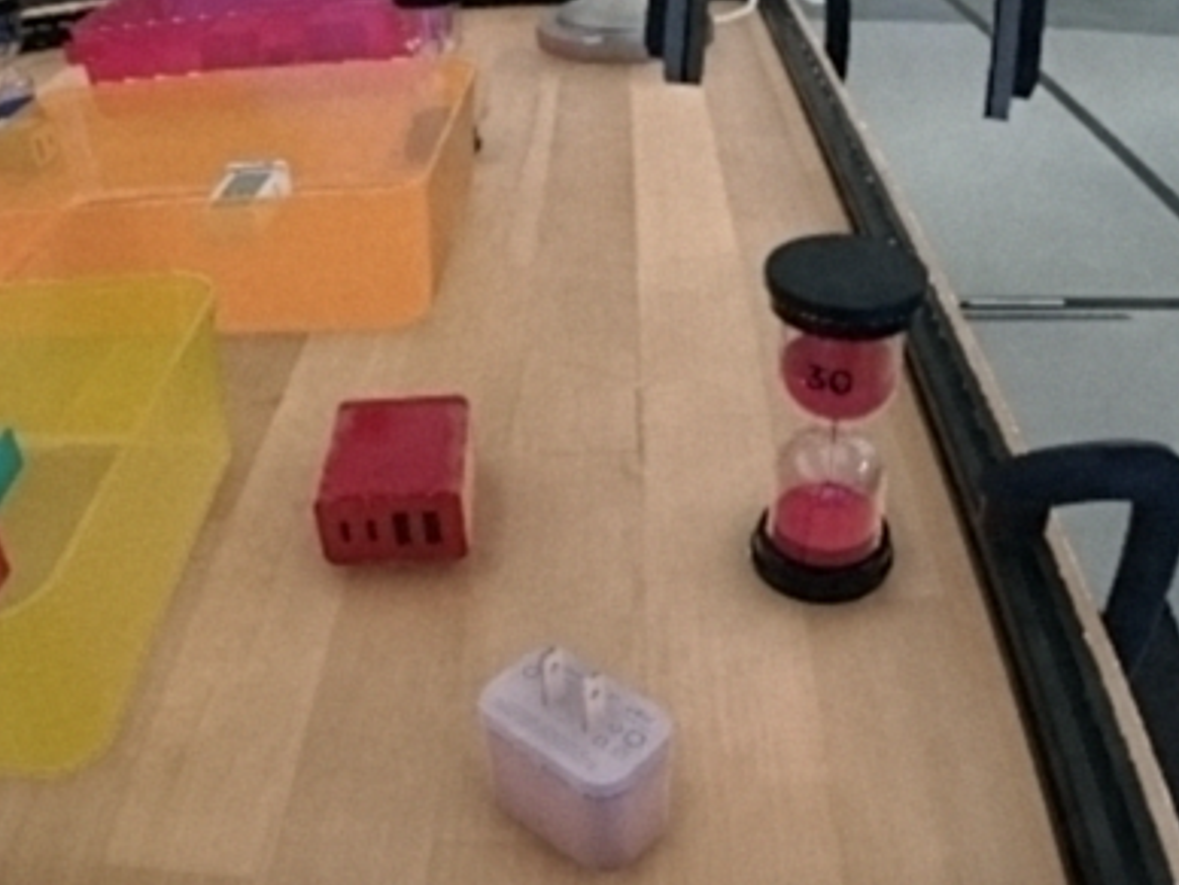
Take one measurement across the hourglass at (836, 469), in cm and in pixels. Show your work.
True span ~ 10.9 cm
Edge pixels: (830, 604), (849, 234)
Apparent span = sqrt((849 - 830)**2 + (604 - 234)**2) = 370 px
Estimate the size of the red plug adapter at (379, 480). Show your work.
True span ~ 4.8 cm
Edge pixels: (319, 480), (473, 480)
Apparent span = 473 - 319 = 154 px
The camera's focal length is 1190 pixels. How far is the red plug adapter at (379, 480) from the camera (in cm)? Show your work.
Distance from the camera = focal length * true span / apparent span = 1190 * 4.8 / 154 = 37.1 cm
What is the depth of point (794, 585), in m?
0.35
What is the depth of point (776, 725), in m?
0.31
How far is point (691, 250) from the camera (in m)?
0.55
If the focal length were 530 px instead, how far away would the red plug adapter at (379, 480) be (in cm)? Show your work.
Distance from the camera = focal length * true span / apparent span = 530 * 4.8 / 154 = 16.5 cm
